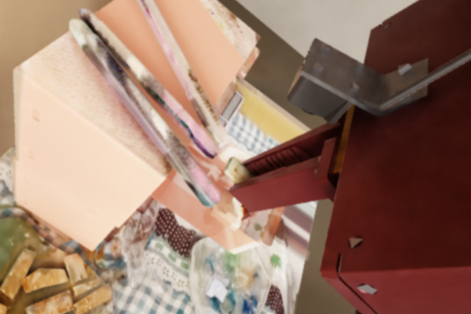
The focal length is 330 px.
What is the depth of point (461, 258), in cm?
7.2
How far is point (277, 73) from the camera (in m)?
1.918
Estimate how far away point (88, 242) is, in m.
0.354
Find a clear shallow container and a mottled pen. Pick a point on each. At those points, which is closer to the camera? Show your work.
Clear shallow container: pixel (246, 266), depth: about 45.7 cm
Mottled pen: pixel (197, 180), depth: about 18.6 cm
Depths: 18.6 < 45.7
Closer to the camera: mottled pen
